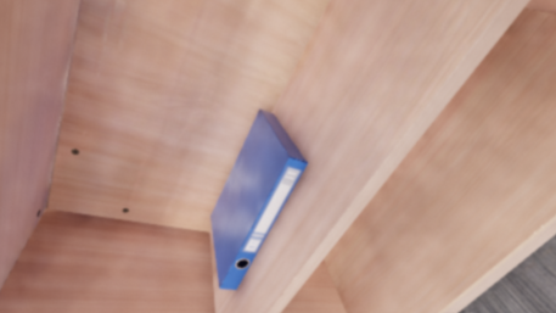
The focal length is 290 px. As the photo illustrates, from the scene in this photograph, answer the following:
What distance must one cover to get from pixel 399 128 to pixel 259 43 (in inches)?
14.65

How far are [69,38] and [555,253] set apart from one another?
3.130 feet

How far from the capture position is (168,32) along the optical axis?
550 mm

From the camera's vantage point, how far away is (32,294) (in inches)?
21.40

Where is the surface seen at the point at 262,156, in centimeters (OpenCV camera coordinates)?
(-3.0, 0.1, 56.9)

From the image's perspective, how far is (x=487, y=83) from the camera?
66.2cm

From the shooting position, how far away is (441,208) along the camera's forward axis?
677 millimetres

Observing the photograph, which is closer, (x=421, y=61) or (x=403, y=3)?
(x=421, y=61)

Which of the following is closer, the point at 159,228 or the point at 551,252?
the point at 551,252

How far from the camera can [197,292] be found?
27.07 inches

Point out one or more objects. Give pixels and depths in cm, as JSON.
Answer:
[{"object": "blue folder", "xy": [240, 214], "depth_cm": 58.8}]

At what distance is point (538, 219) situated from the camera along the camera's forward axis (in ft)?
1.674

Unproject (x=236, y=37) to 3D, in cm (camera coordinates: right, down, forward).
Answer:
(-8.0, -23.3, 58.0)

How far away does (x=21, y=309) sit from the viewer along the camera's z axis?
51.7 cm

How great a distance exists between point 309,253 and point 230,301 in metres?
0.291

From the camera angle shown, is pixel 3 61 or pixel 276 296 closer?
pixel 3 61

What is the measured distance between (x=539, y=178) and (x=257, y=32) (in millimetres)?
606

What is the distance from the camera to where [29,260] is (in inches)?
23.19
